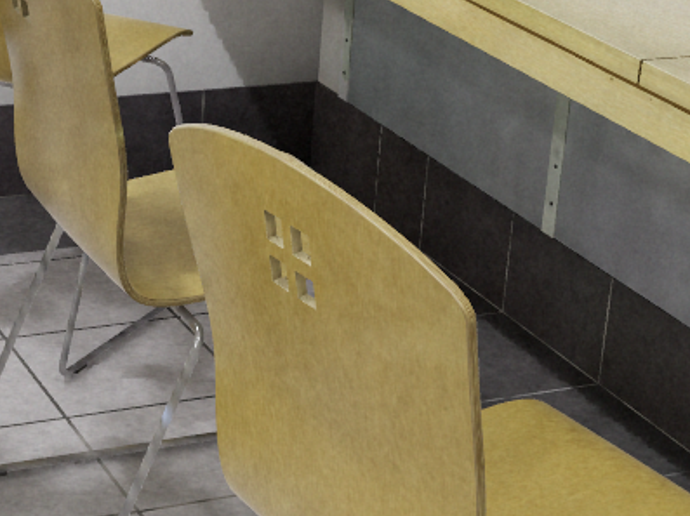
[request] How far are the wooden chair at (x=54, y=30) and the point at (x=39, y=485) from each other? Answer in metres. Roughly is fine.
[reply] 0.8 m
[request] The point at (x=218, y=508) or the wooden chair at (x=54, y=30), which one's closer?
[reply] The wooden chair at (x=54, y=30)
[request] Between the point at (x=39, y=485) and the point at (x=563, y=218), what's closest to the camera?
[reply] The point at (x=39, y=485)
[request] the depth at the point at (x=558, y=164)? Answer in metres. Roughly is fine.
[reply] 3.2 m
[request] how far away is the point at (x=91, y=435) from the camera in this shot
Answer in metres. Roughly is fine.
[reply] 2.9 m
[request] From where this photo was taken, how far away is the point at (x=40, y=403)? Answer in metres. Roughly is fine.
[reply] 3.0 m
